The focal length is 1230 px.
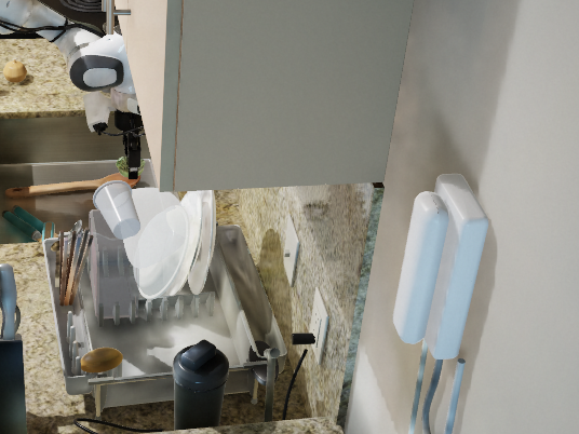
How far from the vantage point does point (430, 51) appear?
153.1cm

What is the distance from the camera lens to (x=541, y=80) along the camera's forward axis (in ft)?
4.026

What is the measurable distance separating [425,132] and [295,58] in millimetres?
193

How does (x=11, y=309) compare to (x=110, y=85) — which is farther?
(x=110, y=85)

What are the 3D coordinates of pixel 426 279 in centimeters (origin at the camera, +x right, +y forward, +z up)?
(15.9, 142.6, -7.2)

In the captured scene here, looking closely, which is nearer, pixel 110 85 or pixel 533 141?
pixel 533 141

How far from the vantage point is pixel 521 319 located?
1.306 metres

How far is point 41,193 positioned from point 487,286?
1.725 metres

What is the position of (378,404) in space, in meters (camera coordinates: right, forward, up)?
(0.132, 1.820, -0.277)

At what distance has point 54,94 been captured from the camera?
300.1 centimetres

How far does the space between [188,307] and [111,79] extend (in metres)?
0.547

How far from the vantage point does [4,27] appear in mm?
2453

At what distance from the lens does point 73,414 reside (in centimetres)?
213.0

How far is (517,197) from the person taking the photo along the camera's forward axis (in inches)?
51.08

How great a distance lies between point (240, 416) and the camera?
85.22 inches

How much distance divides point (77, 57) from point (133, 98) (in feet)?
0.497

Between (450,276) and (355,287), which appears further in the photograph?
(355,287)
